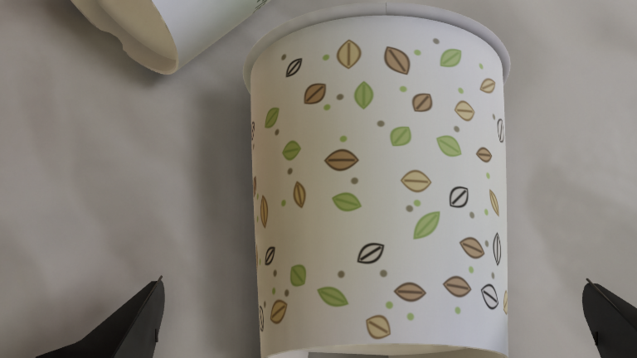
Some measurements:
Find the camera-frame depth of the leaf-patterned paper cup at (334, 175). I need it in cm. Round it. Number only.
14
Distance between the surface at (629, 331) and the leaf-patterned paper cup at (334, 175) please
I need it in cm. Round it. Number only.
6
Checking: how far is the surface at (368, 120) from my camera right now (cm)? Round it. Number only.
14
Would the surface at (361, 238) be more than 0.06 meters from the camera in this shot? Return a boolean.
true
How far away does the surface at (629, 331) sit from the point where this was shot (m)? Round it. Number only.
0.12
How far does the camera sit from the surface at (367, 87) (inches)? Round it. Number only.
6
